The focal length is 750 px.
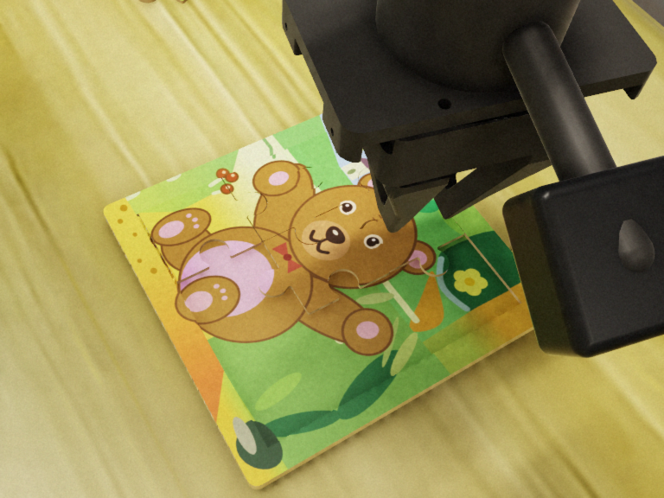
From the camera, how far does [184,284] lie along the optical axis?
12.83 inches

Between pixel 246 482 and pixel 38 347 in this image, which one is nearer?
pixel 246 482

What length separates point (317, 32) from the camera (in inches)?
8.86

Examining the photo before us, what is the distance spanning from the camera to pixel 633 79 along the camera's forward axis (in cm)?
22.7

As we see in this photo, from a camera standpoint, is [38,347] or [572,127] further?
[38,347]

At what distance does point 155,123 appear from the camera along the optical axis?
377mm

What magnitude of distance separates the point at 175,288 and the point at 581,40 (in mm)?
188

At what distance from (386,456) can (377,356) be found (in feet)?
0.134

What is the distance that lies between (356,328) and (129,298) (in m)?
0.099

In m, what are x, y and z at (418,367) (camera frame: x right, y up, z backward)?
(0.035, -0.048, -0.308)

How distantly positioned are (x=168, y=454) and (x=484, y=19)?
0.647 feet

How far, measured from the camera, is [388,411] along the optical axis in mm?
300

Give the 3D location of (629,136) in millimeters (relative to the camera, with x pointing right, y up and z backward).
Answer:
(153, 58, -387)

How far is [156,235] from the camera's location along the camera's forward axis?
0.336 metres

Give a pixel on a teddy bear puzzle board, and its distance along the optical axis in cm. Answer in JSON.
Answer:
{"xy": [247, 351], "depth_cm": 31.1}

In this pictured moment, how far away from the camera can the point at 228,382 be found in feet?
0.988

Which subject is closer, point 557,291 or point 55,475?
point 557,291

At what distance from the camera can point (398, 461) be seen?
11.55 inches
